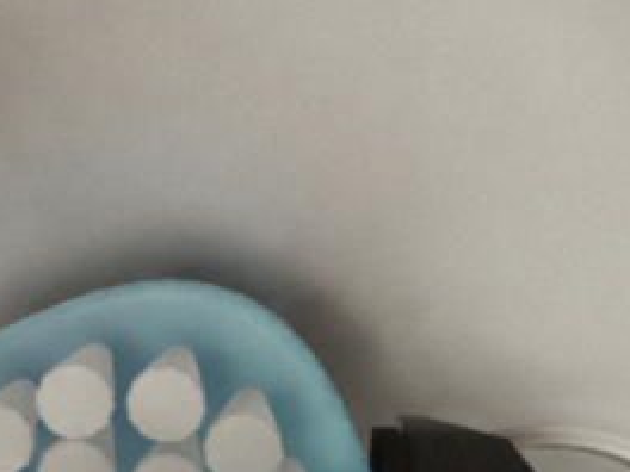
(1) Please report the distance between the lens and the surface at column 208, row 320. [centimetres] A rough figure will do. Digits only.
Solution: 14
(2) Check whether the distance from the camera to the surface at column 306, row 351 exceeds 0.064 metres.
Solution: Yes.
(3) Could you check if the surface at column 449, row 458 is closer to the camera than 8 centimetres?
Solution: No.
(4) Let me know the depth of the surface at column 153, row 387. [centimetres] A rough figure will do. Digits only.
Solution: 13
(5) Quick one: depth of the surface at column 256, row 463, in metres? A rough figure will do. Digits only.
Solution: 0.13
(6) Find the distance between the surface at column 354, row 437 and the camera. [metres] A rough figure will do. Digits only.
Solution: 0.14
